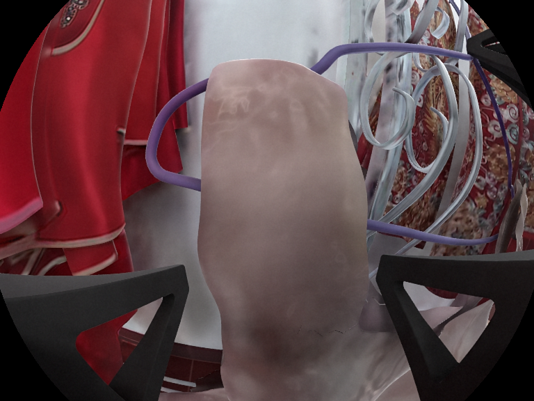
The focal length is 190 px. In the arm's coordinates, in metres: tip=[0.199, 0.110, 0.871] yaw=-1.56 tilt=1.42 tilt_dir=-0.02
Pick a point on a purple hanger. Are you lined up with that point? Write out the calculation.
Purple hanger: at (321, 68)
Spot straight below the gripper: below the image
Offset right in the image ≈ 0.002 m
Offset up in the image ≈ 0.021 m
Image right, in the arm's axes = (cos(yaw), sin(yaw)) = (cos(-1.56), sin(-1.56)) = (0.011, -1.000)
Image up, in the arm's axes = (-sin(yaw), cos(yaw)) = (1.000, 0.011)
Move = offset right × image right + offset up × image up = 0.002 × (0.011, -1.000) + 0.021 × (1.000, 0.011) = (0.021, -0.002) m
New position = tip + move = (0.199, 0.110) + (0.021, -0.002) = (0.220, 0.108) m
Distance to move = √(0.021² + (-0.002)²) = 0.021 m
Lined up (within 0.02 m)? 0.021 ≥ 0.02, so no
